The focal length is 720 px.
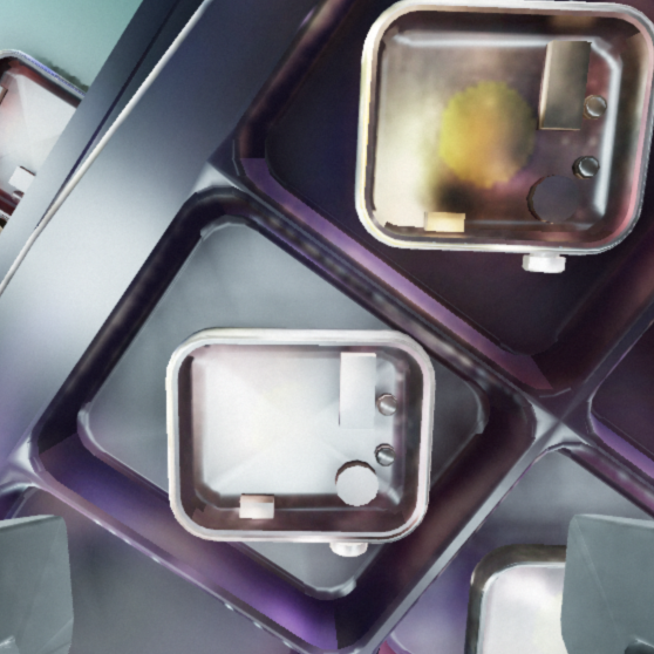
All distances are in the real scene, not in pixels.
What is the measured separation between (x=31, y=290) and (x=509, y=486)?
84 mm

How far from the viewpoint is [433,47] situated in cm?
11.9

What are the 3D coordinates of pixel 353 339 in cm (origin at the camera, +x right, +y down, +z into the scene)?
(0.4, 0.2, 11.8)

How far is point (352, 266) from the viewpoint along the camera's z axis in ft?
0.372

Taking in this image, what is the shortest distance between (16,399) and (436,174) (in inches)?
3.09

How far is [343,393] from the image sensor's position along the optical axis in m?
0.125

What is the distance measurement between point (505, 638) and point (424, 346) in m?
0.060

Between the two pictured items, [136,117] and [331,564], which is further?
[331,564]

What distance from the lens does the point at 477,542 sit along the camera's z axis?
137 mm

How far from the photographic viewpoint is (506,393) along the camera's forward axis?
12.1 centimetres

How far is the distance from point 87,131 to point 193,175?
2.7cm

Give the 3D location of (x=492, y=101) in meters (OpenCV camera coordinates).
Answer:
(0.027, -0.037, 0.121)

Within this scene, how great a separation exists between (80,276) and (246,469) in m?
0.046

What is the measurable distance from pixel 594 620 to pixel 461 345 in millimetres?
53

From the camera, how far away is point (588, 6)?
111 mm

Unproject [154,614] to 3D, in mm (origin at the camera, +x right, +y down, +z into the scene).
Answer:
(-34, 56, 137)

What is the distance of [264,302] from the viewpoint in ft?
0.417

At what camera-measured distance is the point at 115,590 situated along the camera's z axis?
13.6cm

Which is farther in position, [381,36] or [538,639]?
[538,639]

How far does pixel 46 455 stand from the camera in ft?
0.392
